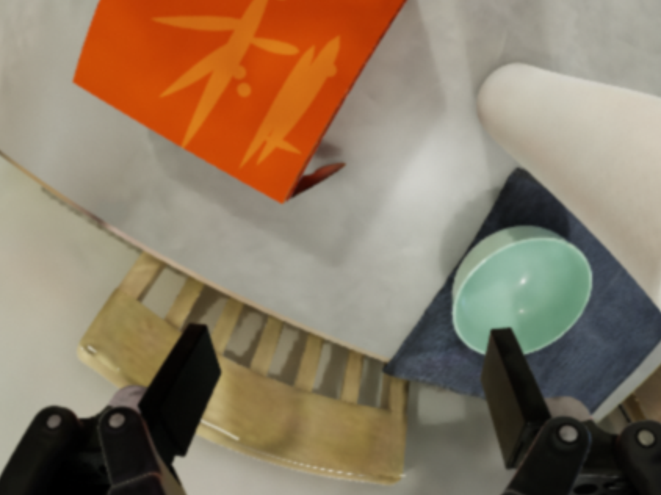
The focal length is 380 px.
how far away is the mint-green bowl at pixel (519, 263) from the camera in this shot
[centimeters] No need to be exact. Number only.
39
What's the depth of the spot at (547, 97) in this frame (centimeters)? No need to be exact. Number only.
18
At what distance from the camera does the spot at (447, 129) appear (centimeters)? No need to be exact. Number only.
33
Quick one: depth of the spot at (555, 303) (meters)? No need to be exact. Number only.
0.38
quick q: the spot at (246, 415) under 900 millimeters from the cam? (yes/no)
yes
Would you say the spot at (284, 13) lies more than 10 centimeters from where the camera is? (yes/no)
yes
